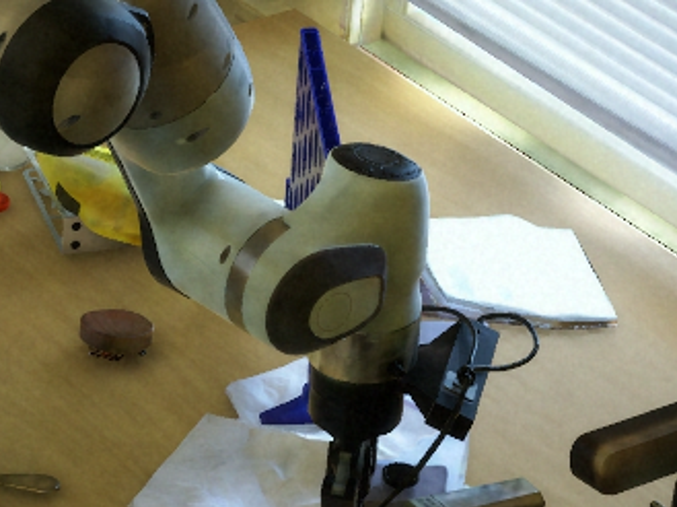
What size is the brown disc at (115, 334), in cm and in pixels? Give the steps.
True size: about 6.5 cm
Edges: (78, 334), (151, 334)
Apparent size = 151 - 78 = 73 px
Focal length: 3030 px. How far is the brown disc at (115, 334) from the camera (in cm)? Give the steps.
Distance = focal length * true size / apparent size = 3030 * 6.5 / 73 = 269.8 cm
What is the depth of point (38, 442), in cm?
255.9
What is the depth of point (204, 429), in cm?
259.2
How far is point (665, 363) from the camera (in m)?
2.742
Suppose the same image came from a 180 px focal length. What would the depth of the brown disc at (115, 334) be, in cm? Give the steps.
Distance = focal length * true size / apparent size = 180 * 6.5 / 73 = 16.0 cm
